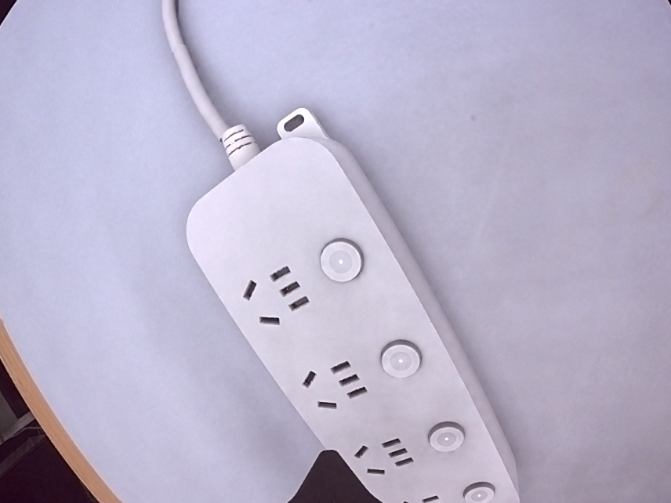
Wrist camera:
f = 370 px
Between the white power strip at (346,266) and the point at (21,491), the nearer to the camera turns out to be the white power strip at (346,266).
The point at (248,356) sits 179 millimeters from the camera.
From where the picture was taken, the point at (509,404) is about 158 millimeters away.
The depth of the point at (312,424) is 145 millimeters.
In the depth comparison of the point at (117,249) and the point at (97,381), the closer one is the point at (117,249).
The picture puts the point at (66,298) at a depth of 201 millimeters.
